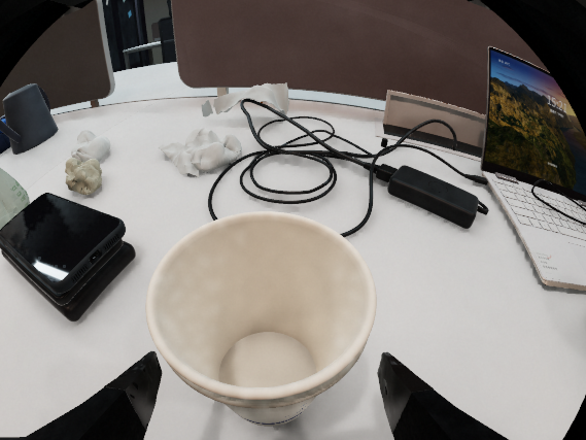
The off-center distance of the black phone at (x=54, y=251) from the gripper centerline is 17.6 centimetres to the left.
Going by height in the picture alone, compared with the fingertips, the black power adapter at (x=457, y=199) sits higher.
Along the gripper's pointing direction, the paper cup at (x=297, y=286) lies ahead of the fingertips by 4.5 centimetres.
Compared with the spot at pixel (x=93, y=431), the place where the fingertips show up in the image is higher.
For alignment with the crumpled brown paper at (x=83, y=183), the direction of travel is left.
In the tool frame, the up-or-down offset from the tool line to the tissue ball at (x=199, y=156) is 5.9 centimetres up.
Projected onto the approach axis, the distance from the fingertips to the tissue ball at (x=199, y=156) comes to 26.8 centimetres.
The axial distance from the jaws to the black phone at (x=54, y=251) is 9.4 centimetres.
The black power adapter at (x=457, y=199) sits 27.0 centimetres from the gripper's fingertips.
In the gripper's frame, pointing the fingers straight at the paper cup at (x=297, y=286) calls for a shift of 1.3 centimetres to the right and 1.1 centimetres up.
